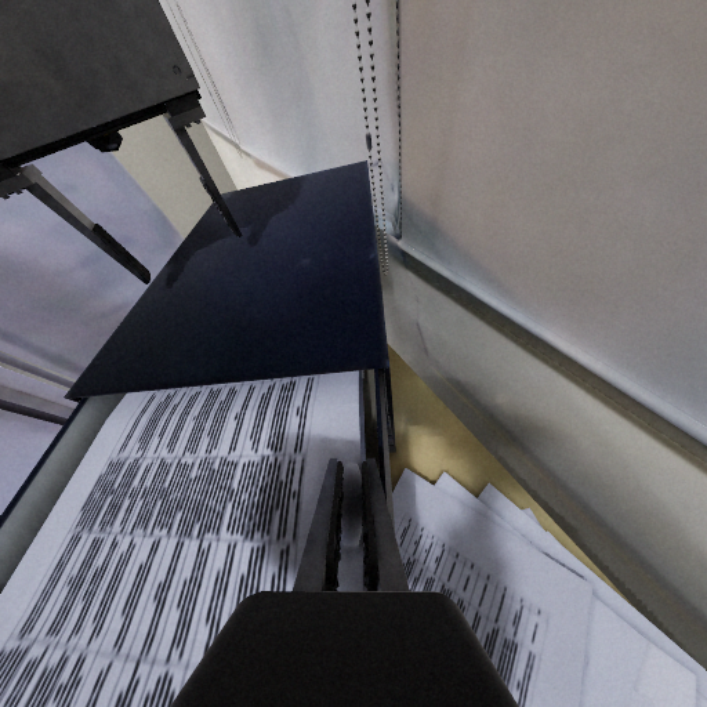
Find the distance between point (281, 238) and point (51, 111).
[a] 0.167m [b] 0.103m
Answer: a
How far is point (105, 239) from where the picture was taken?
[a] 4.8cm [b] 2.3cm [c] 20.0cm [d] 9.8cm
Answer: c
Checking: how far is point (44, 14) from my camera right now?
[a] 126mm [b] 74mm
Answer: a
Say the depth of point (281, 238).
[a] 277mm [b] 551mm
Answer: a
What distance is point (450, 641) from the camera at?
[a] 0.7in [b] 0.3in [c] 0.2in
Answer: a
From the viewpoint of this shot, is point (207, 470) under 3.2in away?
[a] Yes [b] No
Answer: b
